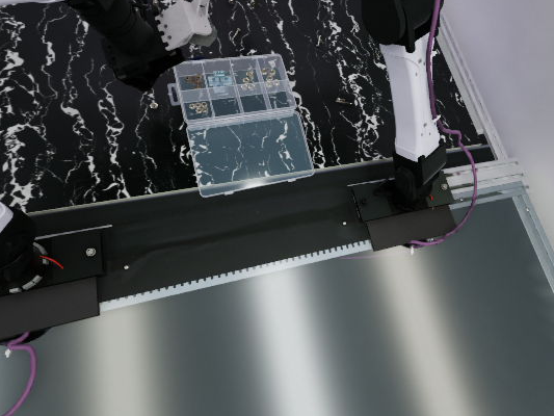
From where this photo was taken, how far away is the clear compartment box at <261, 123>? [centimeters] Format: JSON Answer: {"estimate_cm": 75.7}
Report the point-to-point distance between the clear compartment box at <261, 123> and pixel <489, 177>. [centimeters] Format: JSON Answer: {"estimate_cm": 49.3}
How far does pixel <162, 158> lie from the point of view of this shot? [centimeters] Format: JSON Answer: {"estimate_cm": 74.6}
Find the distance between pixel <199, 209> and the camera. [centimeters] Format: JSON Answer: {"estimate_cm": 71.5}
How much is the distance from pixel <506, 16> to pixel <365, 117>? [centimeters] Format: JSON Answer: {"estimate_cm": 40.5}
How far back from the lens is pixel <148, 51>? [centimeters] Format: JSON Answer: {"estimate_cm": 60.8}
